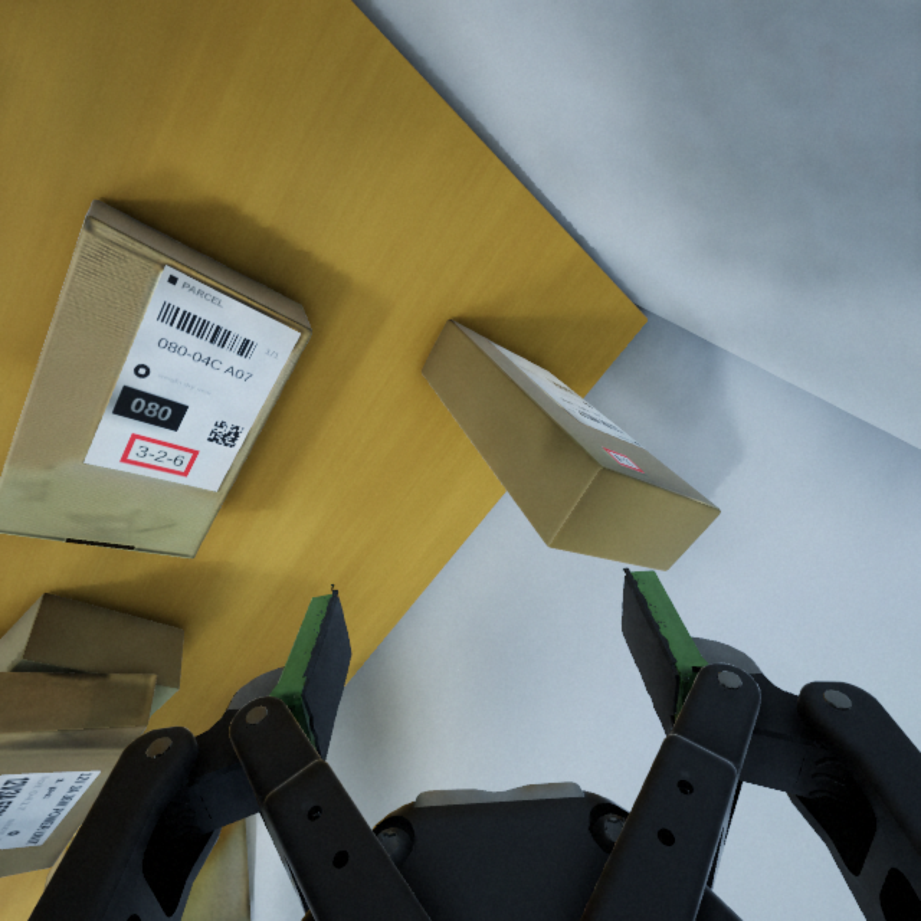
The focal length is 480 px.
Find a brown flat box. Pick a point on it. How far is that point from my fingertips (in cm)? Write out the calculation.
Where the fingertips would meet: at (481, 582), depth ≈ 16.0 cm
Brown flat box: at (114, 413), depth ≈ 28.0 cm
Forward = object depth − fingertip depth = 28.0 − 16.0 = 12.0 cm
Right of the fingertips ≈ -20.7 cm
Down from the fingertips ≈ -6.7 cm
Total distance = √(forward² + right² + down²) = √(12.0² + (-20.7)² + (-6.7)²) = 24.8 cm
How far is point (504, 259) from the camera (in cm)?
37.0
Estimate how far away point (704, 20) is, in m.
0.12
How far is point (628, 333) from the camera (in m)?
0.46
